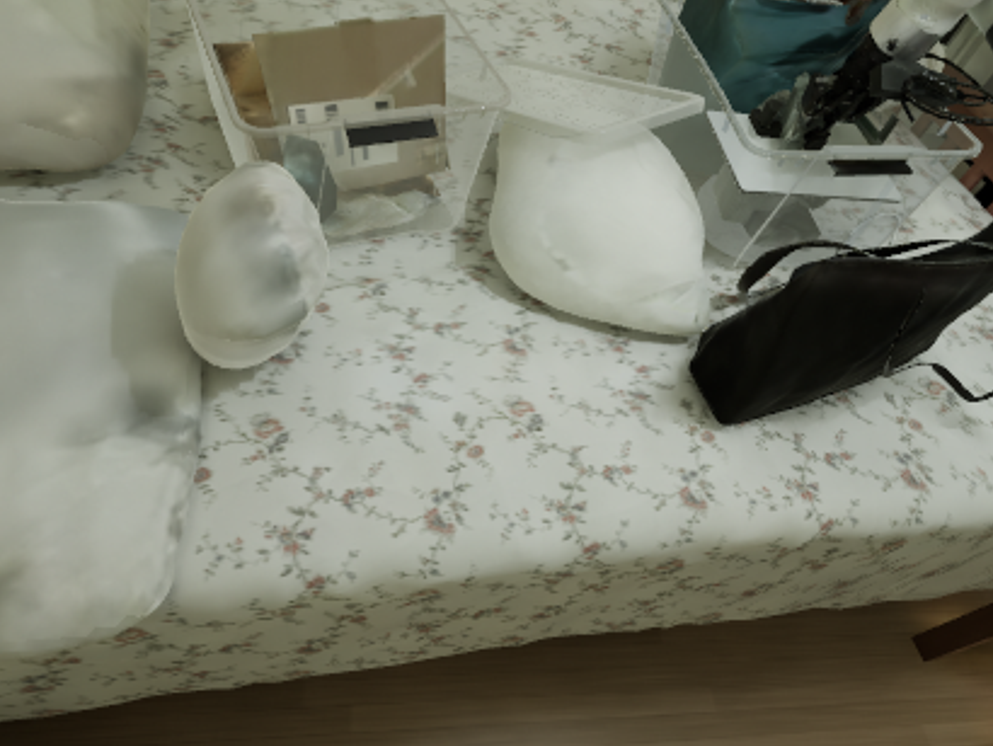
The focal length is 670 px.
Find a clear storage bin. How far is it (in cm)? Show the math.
Location: (362, 158)
Endpoints: (215, 107), (467, 32)
Size in pixels = √((467 − 215)² + (107 − 32)²) = 263 px
Real size ≈ 39.9 cm
Depth = focal length × real size / size in pixels = 670 × 39.9 / 263 = 101.6 cm
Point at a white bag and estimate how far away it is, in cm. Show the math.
Location: (262, 211)
Endpoints: (184, 331), (312, 203)
Size in pixels = √((312 − 184)² + (331 − 203)²) = 181 px
Real size ≈ 20.2 cm
Depth = focal length × real size / size in pixels = 670 × 20.2 / 181 = 74.8 cm
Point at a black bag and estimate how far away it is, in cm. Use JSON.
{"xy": [868, 323], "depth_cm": 83.6}
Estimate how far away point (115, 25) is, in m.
1.117
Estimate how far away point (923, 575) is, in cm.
113.7
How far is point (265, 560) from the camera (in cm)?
73.2
